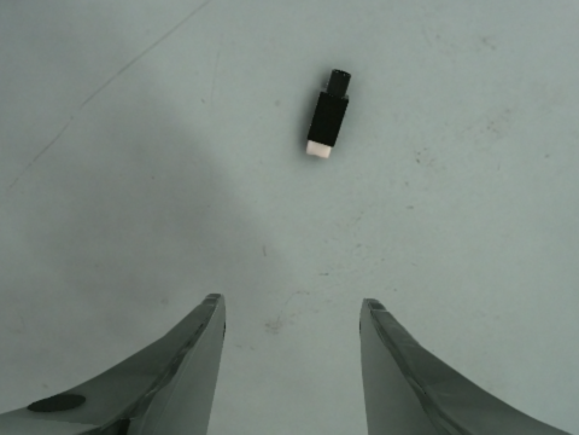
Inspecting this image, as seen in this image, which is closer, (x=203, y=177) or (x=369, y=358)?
(x=369, y=358)

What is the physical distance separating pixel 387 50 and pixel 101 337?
0.26 meters

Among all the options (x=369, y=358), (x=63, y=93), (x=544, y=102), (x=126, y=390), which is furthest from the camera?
(x=63, y=93)

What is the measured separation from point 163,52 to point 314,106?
7.6cm

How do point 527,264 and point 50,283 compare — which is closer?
point 527,264

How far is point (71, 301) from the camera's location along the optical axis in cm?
29.0

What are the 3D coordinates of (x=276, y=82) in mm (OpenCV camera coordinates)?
(-6, -64, 211)

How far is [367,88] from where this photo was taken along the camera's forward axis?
207 millimetres

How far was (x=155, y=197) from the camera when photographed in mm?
248

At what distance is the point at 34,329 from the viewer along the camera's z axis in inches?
12.04

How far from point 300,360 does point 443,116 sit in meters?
0.18

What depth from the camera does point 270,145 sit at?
0.741ft

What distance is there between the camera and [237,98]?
0.22 m

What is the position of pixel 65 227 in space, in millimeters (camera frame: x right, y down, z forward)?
(-133, 6, 264)

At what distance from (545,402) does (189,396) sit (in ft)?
0.89

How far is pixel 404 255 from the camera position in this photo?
0.24m

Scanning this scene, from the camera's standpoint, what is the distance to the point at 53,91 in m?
0.23
